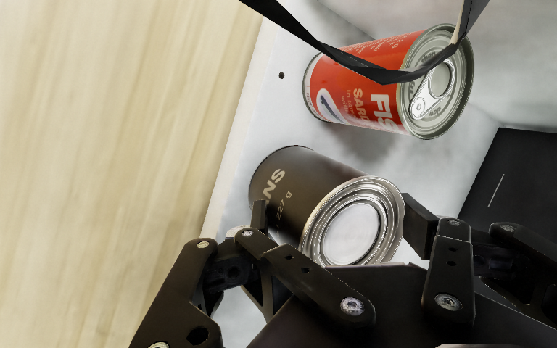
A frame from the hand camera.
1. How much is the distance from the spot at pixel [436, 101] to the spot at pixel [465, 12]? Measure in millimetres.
66
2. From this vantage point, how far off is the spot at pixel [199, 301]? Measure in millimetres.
91
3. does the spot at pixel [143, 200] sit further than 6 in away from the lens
yes
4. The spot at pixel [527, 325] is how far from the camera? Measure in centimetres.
7.0
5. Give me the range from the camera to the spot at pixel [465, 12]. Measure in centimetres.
7.8
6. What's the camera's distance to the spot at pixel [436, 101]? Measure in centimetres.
13.7
